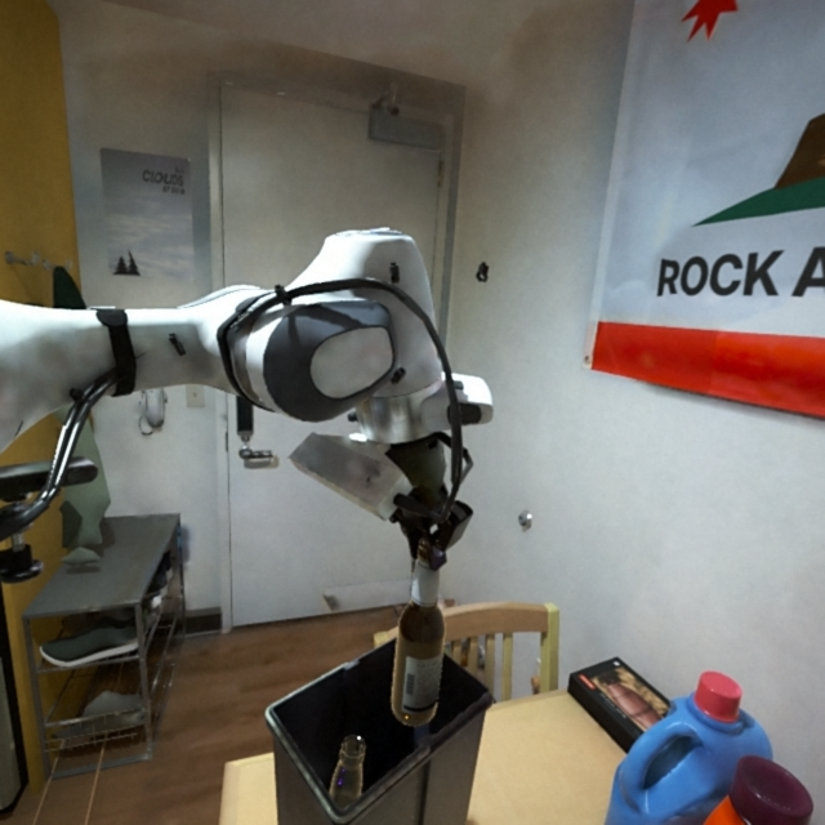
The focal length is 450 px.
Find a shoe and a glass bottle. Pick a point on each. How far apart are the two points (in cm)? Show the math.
Shoe: at (80, 646), depth ≈ 143.0 cm
Glass bottle: at (414, 689), depth ≈ 53.3 cm
Offset across the image ≈ 112.9 cm
Depth offset = 143.0 - 53.3 = 89.7 cm
Distance = √(offset across the image² + depth offset²) = √(112.9² + 89.7²) = 144.2 cm
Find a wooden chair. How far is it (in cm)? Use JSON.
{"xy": [473, 623], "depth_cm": 108.8}
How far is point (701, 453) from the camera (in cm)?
92.2
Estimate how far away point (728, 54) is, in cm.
85.9
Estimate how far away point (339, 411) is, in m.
0.34
